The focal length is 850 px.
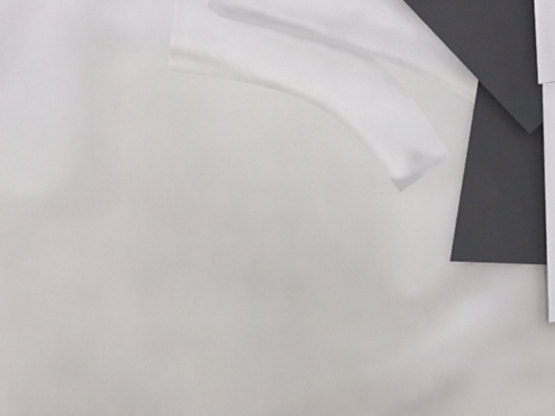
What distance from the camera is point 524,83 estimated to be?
33.3 centimetres

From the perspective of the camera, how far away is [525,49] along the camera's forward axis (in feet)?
1.087

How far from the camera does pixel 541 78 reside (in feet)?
1.084

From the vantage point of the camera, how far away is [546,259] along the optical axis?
1.147ft

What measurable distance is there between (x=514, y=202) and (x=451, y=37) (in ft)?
0.234

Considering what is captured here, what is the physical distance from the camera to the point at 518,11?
1.079ft

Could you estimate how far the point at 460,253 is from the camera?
1.136ft

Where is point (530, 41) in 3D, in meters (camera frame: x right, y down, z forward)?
(0.098, -0.065, 0.331)

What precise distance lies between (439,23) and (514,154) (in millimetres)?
61

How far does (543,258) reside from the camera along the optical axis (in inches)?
13.75

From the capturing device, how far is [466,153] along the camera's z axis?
340 millimetres

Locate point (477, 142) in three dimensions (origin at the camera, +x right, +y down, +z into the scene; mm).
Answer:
(80, -26, 340)

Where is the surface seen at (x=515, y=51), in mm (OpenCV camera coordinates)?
(93, -61, 331)

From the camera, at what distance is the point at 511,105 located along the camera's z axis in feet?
1.097

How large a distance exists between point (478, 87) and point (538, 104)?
0.078 feet
